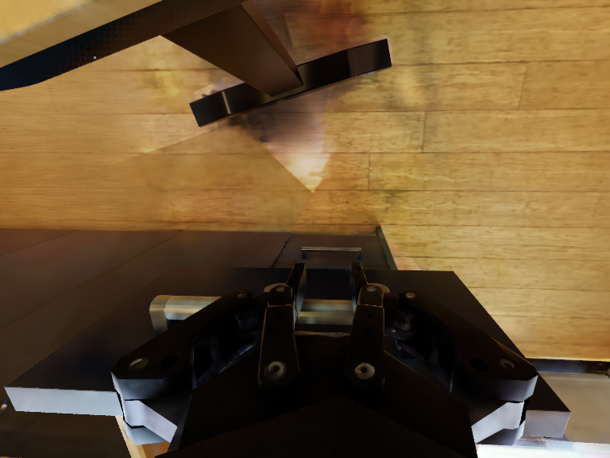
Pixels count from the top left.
### Give the depth of the drawer at pixel (320, 250) relative to the camera. [cm] Leave out the unit.
72.7

### Range to the point at (465, 355), in cm? Leave out the unit.
8.0

### Measure the straight-line distance from the point at (465, 355) to the drawer at pixel (320, 250). [cm] Leave out the unit.
64.7

### How much distance separates the camera from the point at (218, 376), in cm? Leave out the unit.
8.5

